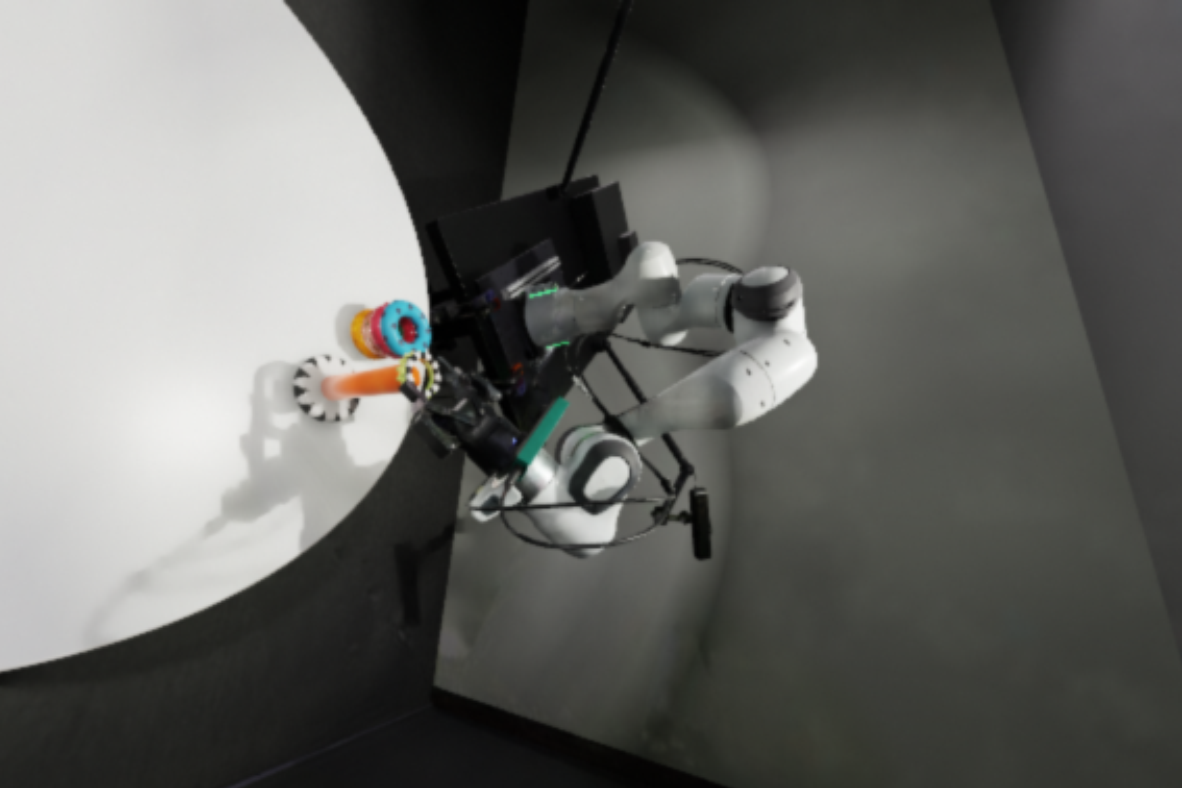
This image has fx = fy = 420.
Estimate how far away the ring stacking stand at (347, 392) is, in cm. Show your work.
Physical span ≈ 8.6 cm
Opposite edges: (347, 362), (347, 416)
Span in pixels = 416 - 362 = 54 px
Distance = focal length · physical span / span in pixels = 420 · 8.6 / 54 = 66.9 cm
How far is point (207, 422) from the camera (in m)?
0.522
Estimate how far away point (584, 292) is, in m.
1.040
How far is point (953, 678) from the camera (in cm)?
132.9
